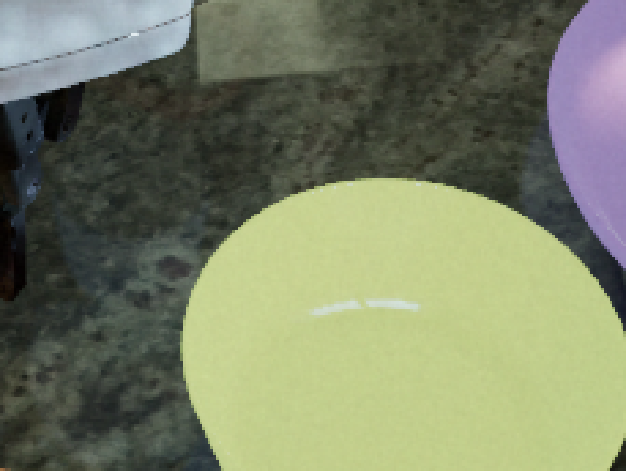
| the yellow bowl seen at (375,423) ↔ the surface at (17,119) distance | 16.3 centimeters |
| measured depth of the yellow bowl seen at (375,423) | 48.5 centimeters |
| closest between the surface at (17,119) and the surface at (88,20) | the surface at (88,20) |
